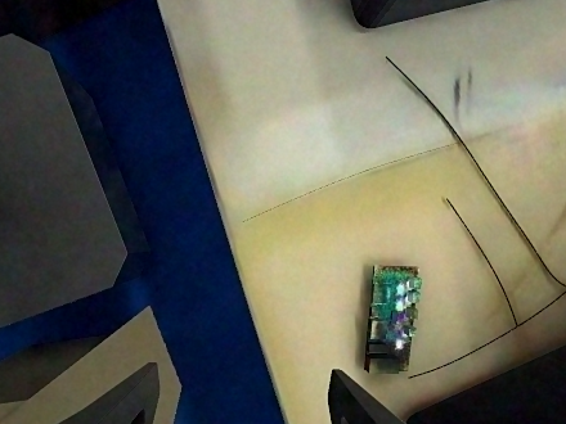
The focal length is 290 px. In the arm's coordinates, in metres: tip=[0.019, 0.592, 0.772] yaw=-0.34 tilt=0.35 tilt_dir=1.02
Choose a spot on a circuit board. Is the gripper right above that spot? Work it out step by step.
Circuit board: at (387, 294)
Going straight down, the gripper lands at: (228, 260)
Gap right in the image ≈ 0.108 m
Gap up in the image ≈ 0.017 m (measured in the arm's xy plane; from this camera angle, the point appears below the landing spot)
Image right, in the arm's axes = (cos(yaw), sin(yaw)) = (cos(-0.34), sin(-0.34)) = (0.943, -0.333)
Image up, in the arm's axes = (-sin(yaw), cos(yaw)) = (0.333, 0.943)
Move = gap right * image right + gap up * image up = 0.108 * (0.943, -0.333) + 0.017 * (0.333, 0.943) = (0.108, -0.020) m
Target = tip + move = (0.019, 0.592) + (0.108, -0.020) = (0.127, 0.572) m
Length of the move = sqrt(0.108^2 + (-0.020)^2) = 0.110 m
Lined up (within 0.02 m)? 0.110 >= 0.02, so no
